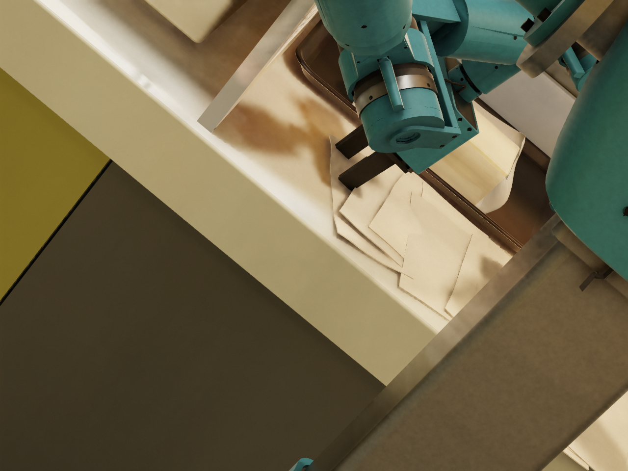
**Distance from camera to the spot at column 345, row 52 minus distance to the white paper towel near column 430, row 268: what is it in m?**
-0.30 metres

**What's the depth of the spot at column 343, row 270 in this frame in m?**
1.81 metres

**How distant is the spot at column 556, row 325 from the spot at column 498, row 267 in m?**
0.69 metres

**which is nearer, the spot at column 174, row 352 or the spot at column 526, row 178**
the spot at column 174, row 352

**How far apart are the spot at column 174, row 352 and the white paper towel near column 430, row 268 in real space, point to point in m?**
0.31 metres

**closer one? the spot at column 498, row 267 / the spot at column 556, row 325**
the spot at column 556, row 325

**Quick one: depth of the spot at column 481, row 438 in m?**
1.38 metres

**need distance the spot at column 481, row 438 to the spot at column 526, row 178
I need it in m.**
0.92 metres

